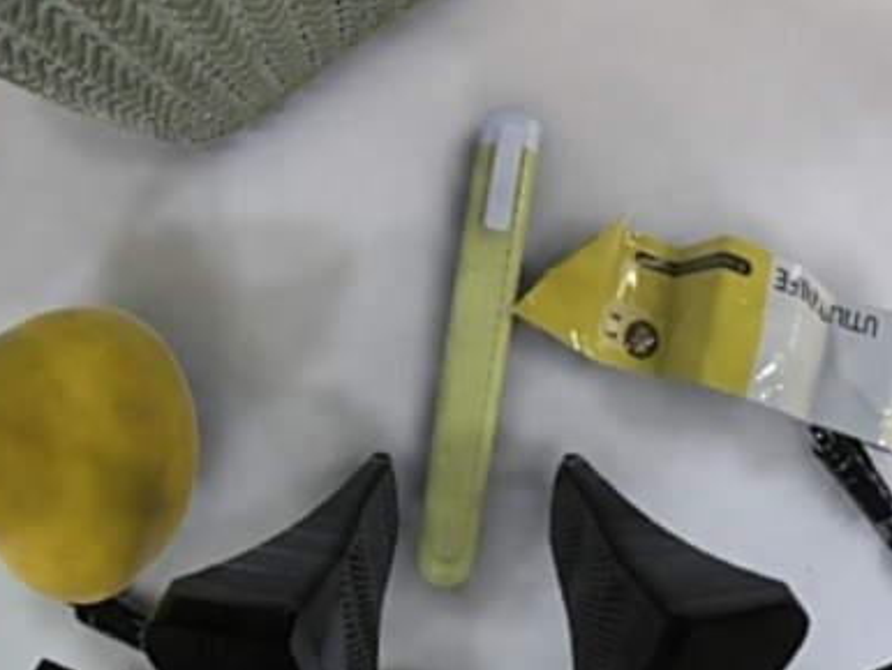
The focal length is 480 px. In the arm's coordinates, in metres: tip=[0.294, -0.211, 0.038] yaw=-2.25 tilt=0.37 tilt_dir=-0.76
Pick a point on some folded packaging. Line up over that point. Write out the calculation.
Folded packaging: at (710, 294)
Going straight down, the gripper lands at: (473, 480)
Gap right in the picture ≈ 0.055 m
Gap up in the picture ≈ 0.048 m
Picture right, in the arm's axes = (cos(yaw), sin(yaw)) = (cos(-2.25), sin(-2.25)) = (-0.628, -0.778)
Picture up, in the arm's axes = (-sin(yaw), cos(yaw)) = (0.778, -0.628)
Move = gap right × picture right + gap up × picture up = 0.055 × (-0.628, -0.778) + 0.048 × (0.778, -0.628) = (0.003, -0.073) m
Target = tip + move = (0.294, -0.211) + (0.003, -0.073) = (0.297, -0.284) m
Distance to move = √(0.003² + (-0.073)²) = 0.073 m
Already lined up (within 0.02 m)? 0.073 ≥ 0.02, so no
